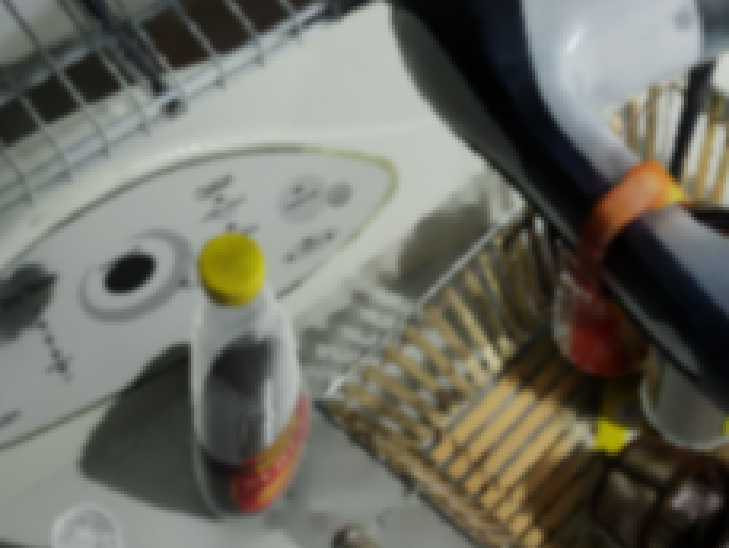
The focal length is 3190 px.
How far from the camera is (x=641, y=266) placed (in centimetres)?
129.0

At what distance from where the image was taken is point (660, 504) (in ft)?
6.11

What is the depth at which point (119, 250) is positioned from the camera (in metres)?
1.92

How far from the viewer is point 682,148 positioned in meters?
1.37

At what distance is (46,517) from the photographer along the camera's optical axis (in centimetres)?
196.1

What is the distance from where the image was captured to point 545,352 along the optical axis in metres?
2.00

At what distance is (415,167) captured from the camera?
1.99 meters

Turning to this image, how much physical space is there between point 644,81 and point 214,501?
64.5 centimetres

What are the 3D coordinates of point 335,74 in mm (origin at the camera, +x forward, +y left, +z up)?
(1983, 18, 124)

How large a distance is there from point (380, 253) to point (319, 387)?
9.4cm

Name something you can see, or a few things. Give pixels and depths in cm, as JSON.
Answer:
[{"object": "dark brown container", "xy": [635, 501], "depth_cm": 187.4}, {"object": "clear bottle", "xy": [237, 431], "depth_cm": 185.9}]

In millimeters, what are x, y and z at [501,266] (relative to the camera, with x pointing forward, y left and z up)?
(2031, -87, 5)

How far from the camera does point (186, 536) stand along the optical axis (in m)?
1.95
